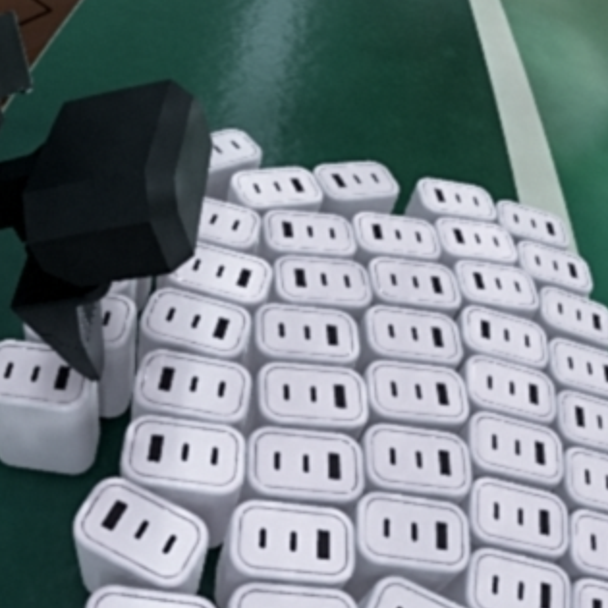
the point at (524, 332) to the white adapter located at (213, 338) straight line: 6 inches
the point at (178, 527) to the point at (549, 388) straight line: 7 inches
the point at (325, 282) to the point at (344, 363) straight line: 2 inches
